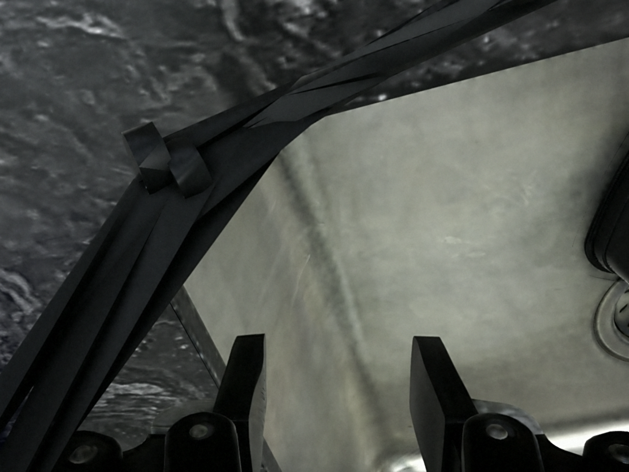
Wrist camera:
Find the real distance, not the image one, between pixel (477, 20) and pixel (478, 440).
6.5 centimeters

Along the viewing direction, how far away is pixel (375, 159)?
31.6 centimeters

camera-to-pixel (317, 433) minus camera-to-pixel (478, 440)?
24.3 centimeters

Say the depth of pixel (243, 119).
6.9 centimeters

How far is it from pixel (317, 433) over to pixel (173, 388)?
14.9 centimeters

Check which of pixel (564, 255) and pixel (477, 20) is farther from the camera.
Pixel (564, 255)

